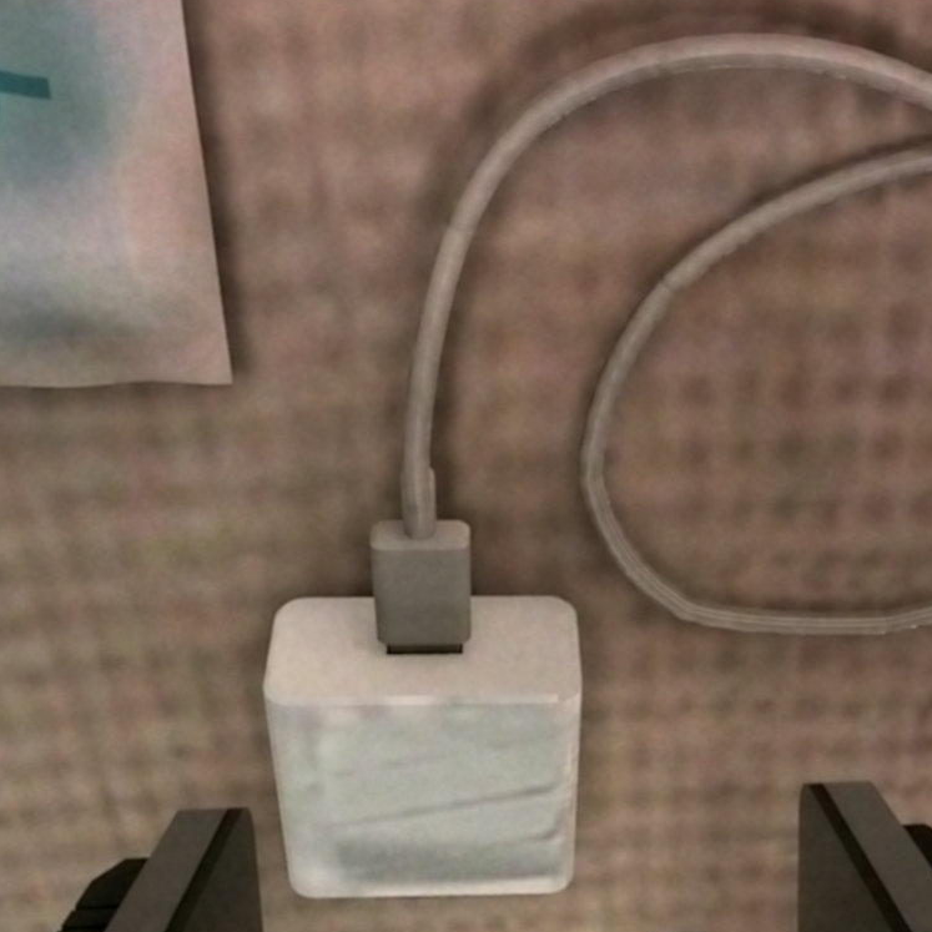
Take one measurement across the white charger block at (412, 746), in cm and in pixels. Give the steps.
True span ≈ 5.1 cm
Opposite edges: (272, 747), (578, 745)
Span in pixels = √((578 - 272)² + (747 - 745)²) = 306 px
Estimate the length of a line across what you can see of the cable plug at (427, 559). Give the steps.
True span ≈ 1.5 cm
Opposite edges: (371, 561), (470, 559)
Span in pixels = √((470 - 371)² + (561 - 559)²) = 99 px
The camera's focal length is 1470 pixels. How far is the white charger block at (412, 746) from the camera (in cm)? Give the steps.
Depth = focal length × true span / span in pixels = 1470 × 5.1 / 306 = 24.5 cm
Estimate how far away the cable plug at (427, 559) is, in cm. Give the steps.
Depth = focal length × true span / span in pixels = 1470 × 1.5 / 99 = 22.3 cm
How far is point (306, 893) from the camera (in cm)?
26.5
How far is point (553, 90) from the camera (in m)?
0.192
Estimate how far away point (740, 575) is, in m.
0.258
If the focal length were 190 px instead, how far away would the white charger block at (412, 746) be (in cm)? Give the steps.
Depth = focal length × true span / span in pixels = 190 × 5.1 / 306 = 3.2 cm
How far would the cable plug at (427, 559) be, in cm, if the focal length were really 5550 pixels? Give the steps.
Depth = focal length × true span / span in pixels = 5550 × 1.5 / 99 = 84.1 cm
